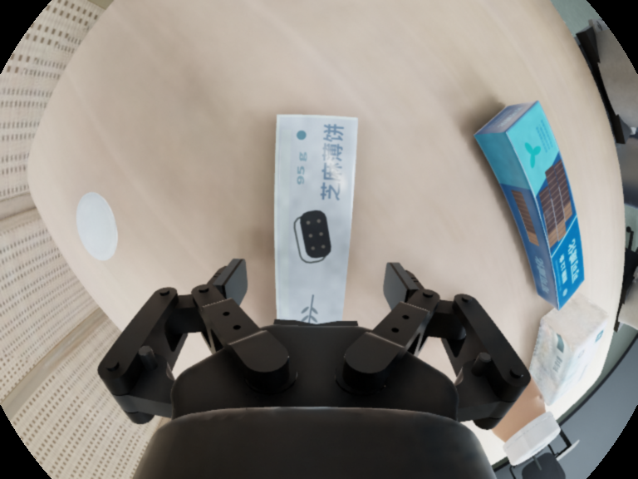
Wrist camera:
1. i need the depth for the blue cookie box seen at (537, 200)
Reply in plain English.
The blue cookie box seen at (537, 200) lies at roughly 138 mm from the camera.
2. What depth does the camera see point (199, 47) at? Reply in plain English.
The z-distance from the camera to point (199, 47) is 142 mm.
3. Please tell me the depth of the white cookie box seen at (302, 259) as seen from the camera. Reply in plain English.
The distance from the camera to the white cookie box seen at (302, 259) comes out to 145 mm.
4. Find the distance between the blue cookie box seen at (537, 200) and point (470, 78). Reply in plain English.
The segment joining the blue cookie box seen at (537, 200) and point (470, 78) has a length of 114 mm.
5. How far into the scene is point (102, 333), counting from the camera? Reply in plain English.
Point (102, 333) appears at a camera distance of 623 mm.
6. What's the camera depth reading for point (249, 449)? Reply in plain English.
Point (249, 449) sits 20 mm from the camera.
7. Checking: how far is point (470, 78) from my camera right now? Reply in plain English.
In camera coordinates, point (470, 78) has a depth of 149 mm.
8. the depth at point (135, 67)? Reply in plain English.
From the viewpoint of this photo, point (135, 67) is 142 mm away.
